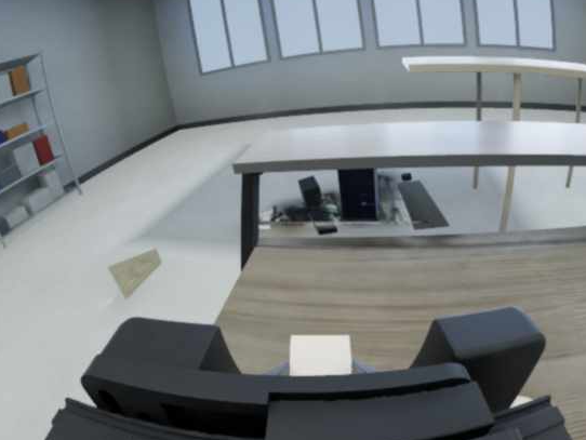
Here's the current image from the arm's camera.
Prompt: Which is the more faraway one, the point at (441, 295) or the point at (580, 359)?
Response: point at (441, 295)

Prompt: How far is it from the point at (384, 288) over to the point at (508, 252)? [inches] Just the number.
Response: 6.8

Prompt: Is the point at (384, 288) nearer to the camera than the point at (296, 373), or the other way round?
Response: point at (296, 373)

Prompt: So how far away from us is the point at (521, 284) in this picture? [inches] Just the number.
Response: 11.1

Prompt: How far is the point at (508, 252) from me, looking through this camera? [inches] Just the number.
Response: 13.1

